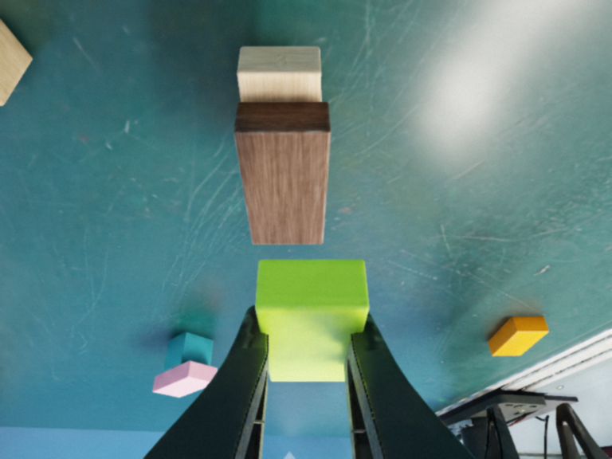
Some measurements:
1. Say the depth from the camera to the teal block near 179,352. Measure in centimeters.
37.6cm
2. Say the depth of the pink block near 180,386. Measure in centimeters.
37.2cm
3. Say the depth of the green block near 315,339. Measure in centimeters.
10.4cm
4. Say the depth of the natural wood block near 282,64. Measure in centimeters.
12.7cm
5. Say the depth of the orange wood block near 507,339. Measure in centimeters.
37.6cm
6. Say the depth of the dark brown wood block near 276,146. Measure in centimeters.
12.8cm
